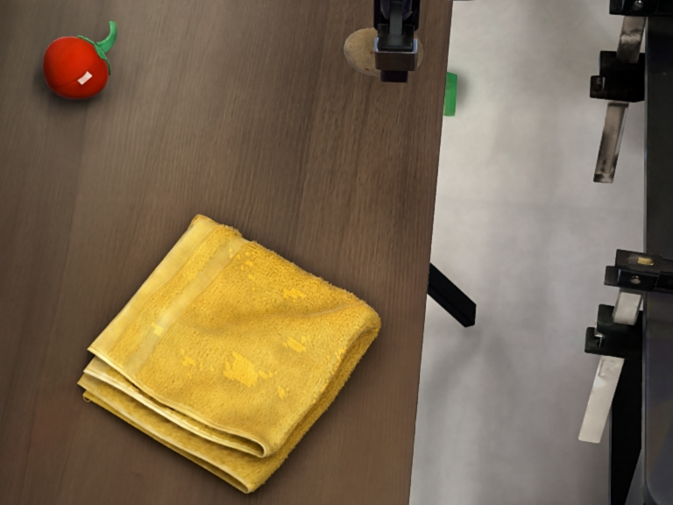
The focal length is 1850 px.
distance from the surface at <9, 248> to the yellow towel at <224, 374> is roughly 0.22 m
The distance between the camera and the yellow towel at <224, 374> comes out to 1.39 m.
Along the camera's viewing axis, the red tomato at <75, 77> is 1.51 m out.
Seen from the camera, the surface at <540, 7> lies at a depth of 2.53 m.
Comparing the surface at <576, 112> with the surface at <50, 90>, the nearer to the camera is the surface at <50, 90>.
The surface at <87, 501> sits 1.35 m from the camera.
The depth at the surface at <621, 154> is 2.39 m.
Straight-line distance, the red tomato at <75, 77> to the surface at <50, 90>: 0.05 m.
